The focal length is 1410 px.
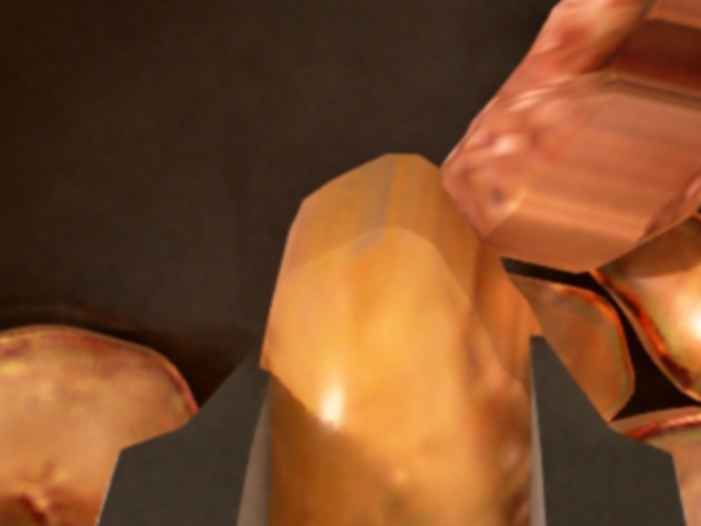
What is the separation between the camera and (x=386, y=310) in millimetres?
151

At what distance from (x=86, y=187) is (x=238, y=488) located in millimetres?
77

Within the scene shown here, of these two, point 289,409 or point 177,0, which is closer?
point 289,409

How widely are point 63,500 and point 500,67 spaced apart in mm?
85

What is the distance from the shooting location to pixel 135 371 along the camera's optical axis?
0.192m

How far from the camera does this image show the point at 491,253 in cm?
16.6

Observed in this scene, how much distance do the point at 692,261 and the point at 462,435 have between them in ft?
0.159

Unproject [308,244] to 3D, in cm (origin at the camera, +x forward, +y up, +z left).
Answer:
(15.9, 0.2, 0.5)

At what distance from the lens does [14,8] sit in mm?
178

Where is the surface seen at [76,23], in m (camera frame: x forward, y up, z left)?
(0.184, 0.031, 0.035)

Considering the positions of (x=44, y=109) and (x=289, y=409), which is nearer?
(x=289, y=409)

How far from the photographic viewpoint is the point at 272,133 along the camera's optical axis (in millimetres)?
200

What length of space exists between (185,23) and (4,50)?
24 millimetres

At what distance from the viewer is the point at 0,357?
0.602 feet

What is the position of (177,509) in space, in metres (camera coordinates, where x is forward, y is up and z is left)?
(0.127, -0.022, 0.015)

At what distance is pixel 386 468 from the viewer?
0.147 meters

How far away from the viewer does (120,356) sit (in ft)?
0.630

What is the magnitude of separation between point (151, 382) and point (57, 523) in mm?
22

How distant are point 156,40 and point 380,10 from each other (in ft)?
0.102

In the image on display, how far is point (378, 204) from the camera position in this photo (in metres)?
0.159
